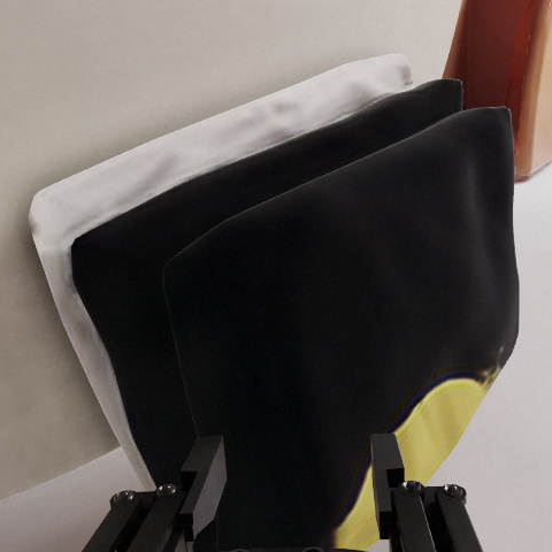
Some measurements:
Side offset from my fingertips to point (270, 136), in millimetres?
Left 18 mm.
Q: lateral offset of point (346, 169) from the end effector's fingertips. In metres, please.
Right 0.016 m.
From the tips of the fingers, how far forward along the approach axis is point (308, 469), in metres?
Approximately 0.017 m.
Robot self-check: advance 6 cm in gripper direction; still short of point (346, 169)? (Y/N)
Y.
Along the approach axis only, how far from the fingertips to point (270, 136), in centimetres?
Approximately 11.0 cm.
